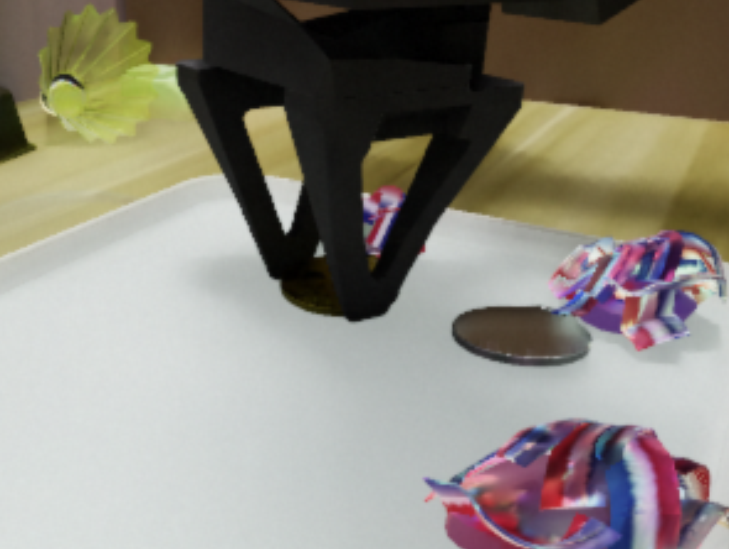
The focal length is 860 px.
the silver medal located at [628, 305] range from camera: 0.273 metres
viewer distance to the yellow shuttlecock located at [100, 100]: 0.523 metres
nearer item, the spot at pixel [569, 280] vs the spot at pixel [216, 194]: the spot at pixel [569, 280]
